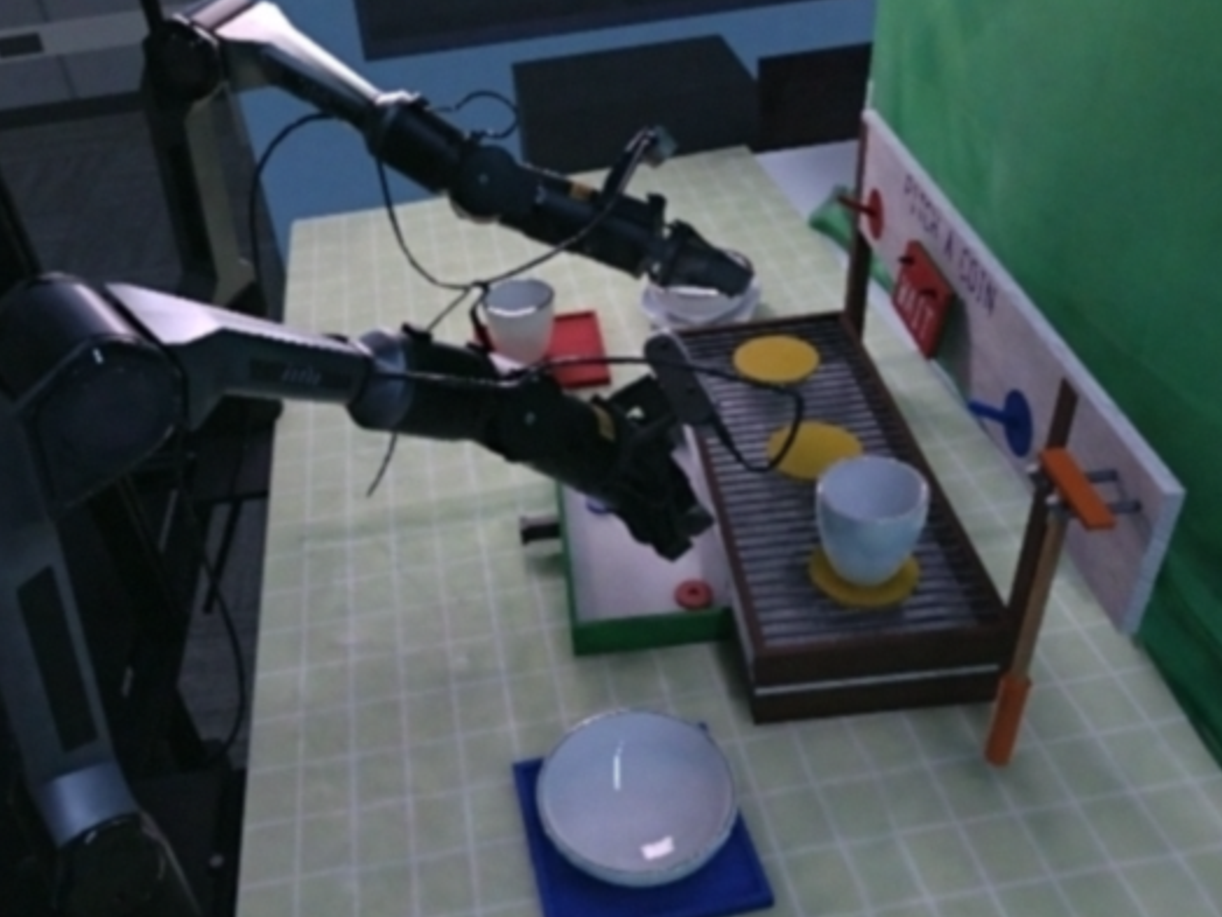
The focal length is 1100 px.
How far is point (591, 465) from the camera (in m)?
0.711
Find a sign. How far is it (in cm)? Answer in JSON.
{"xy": [933, 320], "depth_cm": 79.1}
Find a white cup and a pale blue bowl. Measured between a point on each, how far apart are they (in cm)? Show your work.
White cup: at (868, 544), depth ≈ 73.7 cm
Pale blue bowl: at (665, 785), depth ≈ 74.1 cm
Gap across the image ≈ 21.0 cm
Depth gap = 74.1 − 73.7 = 0.4 cm
Total distance = √(gap across the image² + depth gap²) = √(21.0² + 0.4²) = 21.0 cm
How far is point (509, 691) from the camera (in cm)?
83.8
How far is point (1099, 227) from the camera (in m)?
0.826
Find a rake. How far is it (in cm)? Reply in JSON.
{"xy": [994, 754], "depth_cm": 70.6}
